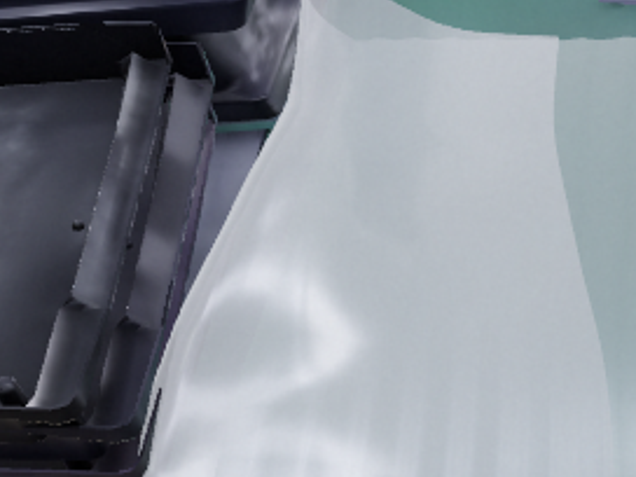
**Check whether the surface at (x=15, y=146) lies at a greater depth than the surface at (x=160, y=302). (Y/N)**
Y

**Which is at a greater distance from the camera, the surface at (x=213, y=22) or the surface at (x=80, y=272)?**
the surface at (x=213, y=22)

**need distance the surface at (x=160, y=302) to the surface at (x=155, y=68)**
18.6 cm

